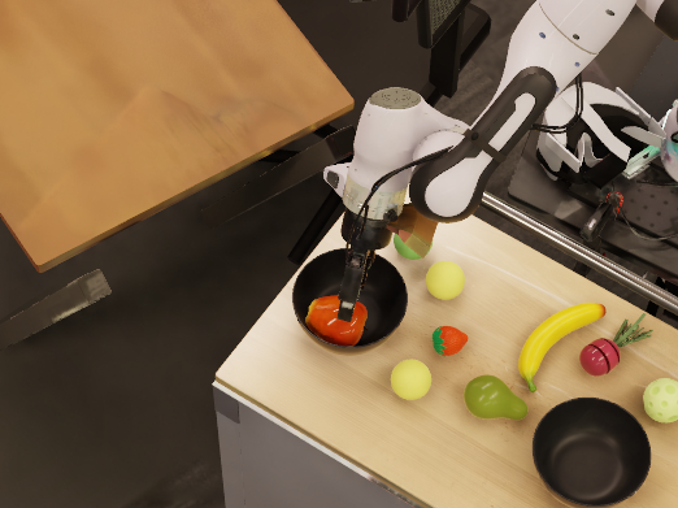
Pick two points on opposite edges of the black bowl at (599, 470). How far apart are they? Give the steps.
Actual size ≈ 16.8 cm
Edges: (532, 454), (650, 454)
Size in pixels = 650 - 532 = 118 px
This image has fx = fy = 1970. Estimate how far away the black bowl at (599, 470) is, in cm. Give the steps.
Distance from the camera = focal length * actual size / size in pixels = 1970 * 16.8 / 118 = 280.5 cm
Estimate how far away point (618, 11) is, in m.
2.611
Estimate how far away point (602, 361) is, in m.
2.889
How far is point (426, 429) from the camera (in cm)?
287.4
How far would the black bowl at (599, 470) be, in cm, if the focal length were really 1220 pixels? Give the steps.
Distance from the camera = focal length * actual size / size in pixels = 1220 * 16.8 / 118 = 173.7 cm
